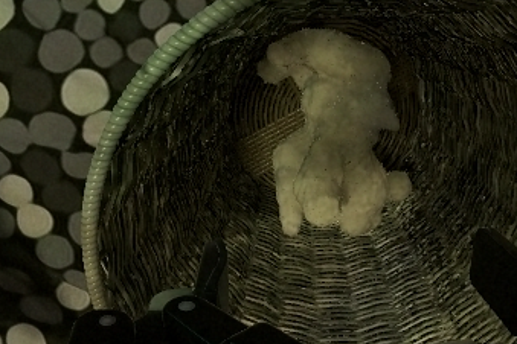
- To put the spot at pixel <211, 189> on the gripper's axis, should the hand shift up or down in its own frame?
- down
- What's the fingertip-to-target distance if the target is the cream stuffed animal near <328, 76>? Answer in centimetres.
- roughly 22.9 centimetres
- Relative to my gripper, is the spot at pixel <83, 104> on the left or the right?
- left
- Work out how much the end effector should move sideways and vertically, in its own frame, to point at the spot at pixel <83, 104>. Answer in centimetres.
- 18.5 centimetres to the left, 1.5 centimetres up
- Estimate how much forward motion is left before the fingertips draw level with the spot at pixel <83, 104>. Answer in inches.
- roughly 10.5 inches
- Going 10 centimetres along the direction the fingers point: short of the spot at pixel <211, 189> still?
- yes
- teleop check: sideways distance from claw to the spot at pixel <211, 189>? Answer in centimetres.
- 6.5 centimetres to the left
